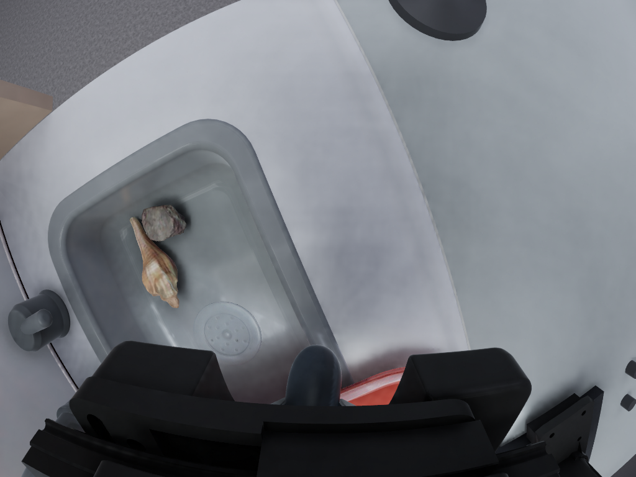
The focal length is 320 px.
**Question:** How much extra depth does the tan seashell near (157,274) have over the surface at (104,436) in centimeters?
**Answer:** around 19.0 cm

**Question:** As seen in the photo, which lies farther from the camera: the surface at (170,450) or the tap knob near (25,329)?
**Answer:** the tap knob near (25,329)

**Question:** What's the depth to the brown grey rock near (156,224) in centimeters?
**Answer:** around 22.7 cm

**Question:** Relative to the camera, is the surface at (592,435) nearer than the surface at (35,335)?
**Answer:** no

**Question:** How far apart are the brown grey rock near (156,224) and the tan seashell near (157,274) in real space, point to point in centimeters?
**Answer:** around 3.9 cm

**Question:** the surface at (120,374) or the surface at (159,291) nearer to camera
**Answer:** the surface at (120,374)

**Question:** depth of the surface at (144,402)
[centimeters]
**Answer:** around 3.5 cm

